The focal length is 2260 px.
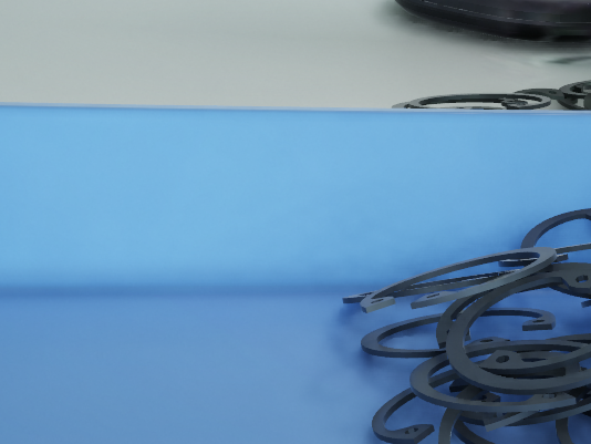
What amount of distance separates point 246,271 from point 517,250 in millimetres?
60

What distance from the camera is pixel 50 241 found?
42.9cm

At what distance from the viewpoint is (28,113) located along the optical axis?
1.405 ft

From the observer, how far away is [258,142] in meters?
0.439

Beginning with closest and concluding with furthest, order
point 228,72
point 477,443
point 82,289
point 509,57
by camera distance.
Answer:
1. point 477,443
2. point 82,289
3. point 228,72
4. point 509,57

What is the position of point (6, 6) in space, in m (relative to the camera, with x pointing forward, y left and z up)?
(0.676, 0.087, 0.065)

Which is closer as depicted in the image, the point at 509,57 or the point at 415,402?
the point at 415,402

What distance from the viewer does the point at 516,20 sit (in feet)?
2.180

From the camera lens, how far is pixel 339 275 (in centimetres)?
44.1

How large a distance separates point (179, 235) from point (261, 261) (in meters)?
0.017

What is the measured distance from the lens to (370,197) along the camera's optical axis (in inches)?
17.46

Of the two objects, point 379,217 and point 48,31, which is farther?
point 48,31

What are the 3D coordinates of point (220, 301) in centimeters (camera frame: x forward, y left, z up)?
(42.9, 1.4, -1.5)

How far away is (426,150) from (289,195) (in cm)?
2.9

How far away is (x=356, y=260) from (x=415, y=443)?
9.2cm

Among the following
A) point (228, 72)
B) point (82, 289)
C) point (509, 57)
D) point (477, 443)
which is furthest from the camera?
point (509, 57)

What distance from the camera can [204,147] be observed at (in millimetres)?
436

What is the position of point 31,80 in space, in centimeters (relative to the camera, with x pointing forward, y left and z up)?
(59.3, 6.9, 3.7)

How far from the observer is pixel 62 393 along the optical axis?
380 mm

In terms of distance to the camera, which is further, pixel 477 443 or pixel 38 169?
pixel 38 169

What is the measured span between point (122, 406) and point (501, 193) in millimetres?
108

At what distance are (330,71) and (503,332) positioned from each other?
0.213m

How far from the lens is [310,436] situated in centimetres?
36.9
